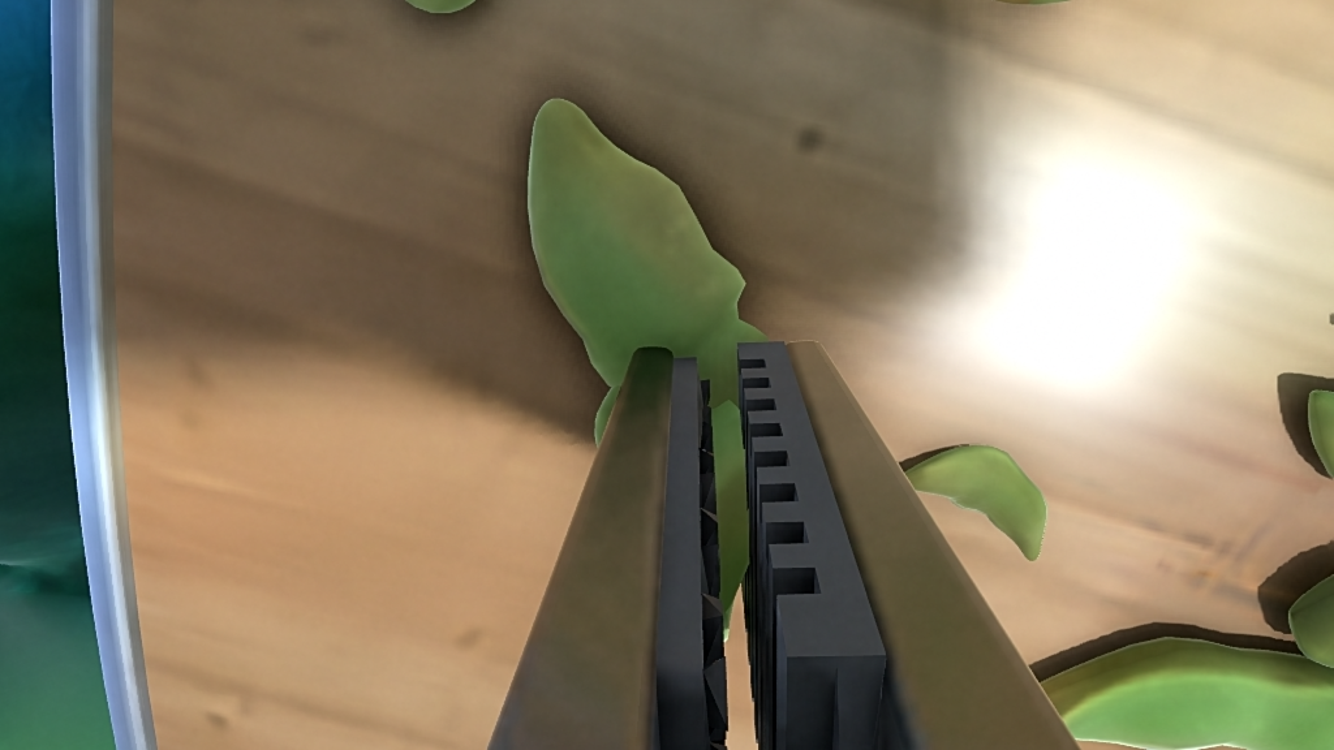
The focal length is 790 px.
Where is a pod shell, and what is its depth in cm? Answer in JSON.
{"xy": [612, 232], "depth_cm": 6.6}
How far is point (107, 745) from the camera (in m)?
0.309
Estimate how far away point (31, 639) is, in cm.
28.8
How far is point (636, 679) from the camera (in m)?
0.032
